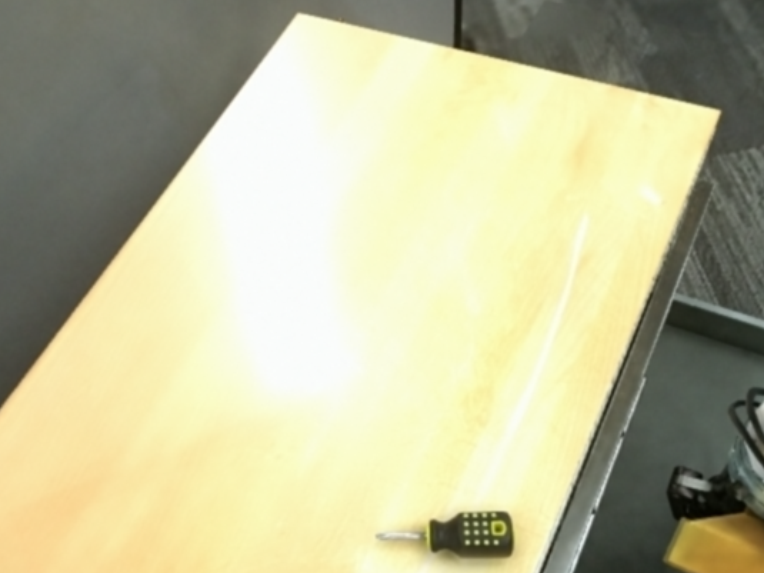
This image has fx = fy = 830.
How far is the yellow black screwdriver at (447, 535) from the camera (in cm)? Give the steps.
Physical span ≈ 9.8 cm
Edges: (375, 535), (515, 535)
Span in pixels = 515 - 375 = 140 px
Distance = focal length * physical span / span in pixels = 830 * 9.8 / 140 = 58.1 cm
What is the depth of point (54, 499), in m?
0.669
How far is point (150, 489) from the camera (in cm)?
66.2
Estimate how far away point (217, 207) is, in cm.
80.1
